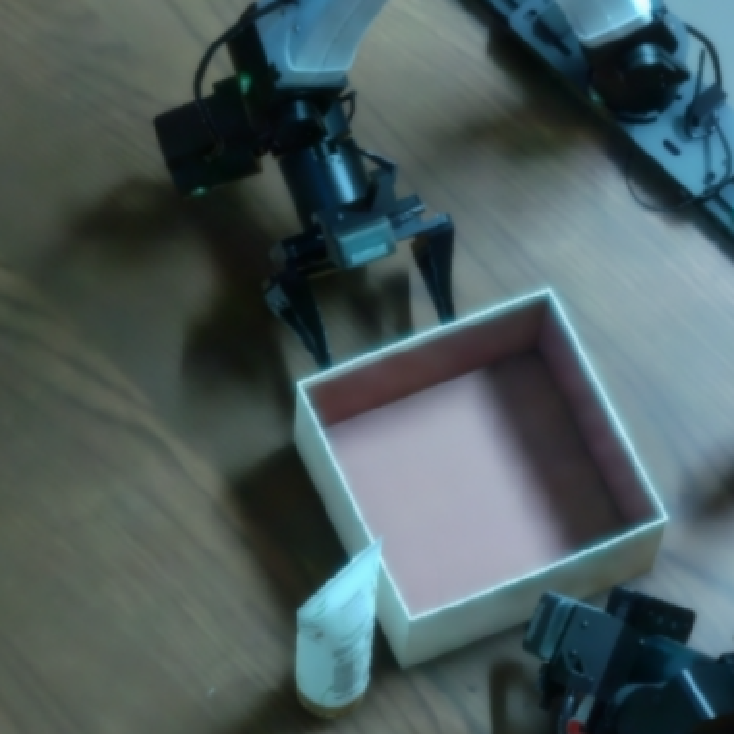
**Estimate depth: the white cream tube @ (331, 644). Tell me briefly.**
The camera sees the white cream tube @ (331, 644) at a depth of 2.96 m.

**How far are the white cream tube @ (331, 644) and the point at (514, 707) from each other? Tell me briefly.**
The distance of the white cream tube @ (331, 644) from the point at (514, 707) is about 0.19 m.

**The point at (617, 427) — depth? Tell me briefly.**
Seen from the camera, the point at (617, 427) lies at a depth of 3.09 m.

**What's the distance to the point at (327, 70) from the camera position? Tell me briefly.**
The point at (327, 70) has a depth from the camera of 3.05 m.

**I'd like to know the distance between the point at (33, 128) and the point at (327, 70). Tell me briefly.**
As the crow flies, the point at (33, 128) to the point at (327, 70) is 0.30 m.

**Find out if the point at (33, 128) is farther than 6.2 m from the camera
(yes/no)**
no

